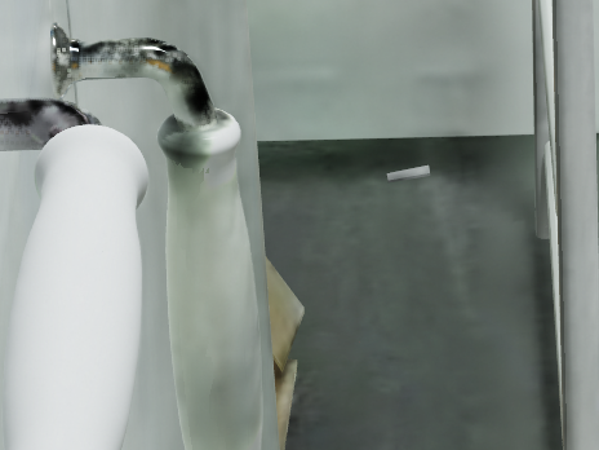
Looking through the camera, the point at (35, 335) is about 0.645 m away.
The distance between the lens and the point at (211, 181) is 0.947 m.
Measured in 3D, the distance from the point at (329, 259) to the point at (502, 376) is 0.142 m.
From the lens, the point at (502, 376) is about 2.183 m away.
